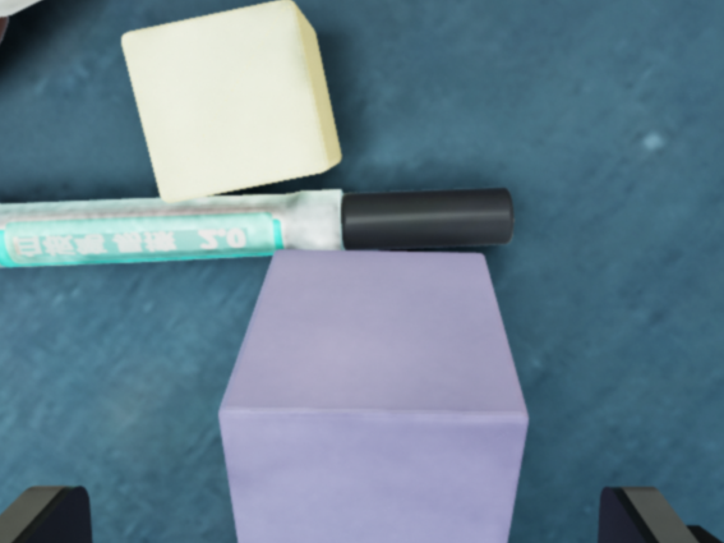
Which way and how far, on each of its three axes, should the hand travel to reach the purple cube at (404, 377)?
0.4 inches to the right, then 0.8 inches up, then 0.4 inches forward.
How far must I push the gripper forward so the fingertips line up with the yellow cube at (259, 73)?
1.3 inches.
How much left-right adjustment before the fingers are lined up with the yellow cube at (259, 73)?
0.7 inches to the left.
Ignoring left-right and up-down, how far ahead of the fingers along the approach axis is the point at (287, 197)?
2.2 inches.
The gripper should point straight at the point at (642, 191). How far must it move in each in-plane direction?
2.9 inches to the right, then 1.8 inches up.
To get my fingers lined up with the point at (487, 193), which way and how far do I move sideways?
1.2 inches to the right.
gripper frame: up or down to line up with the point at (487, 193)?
Up.
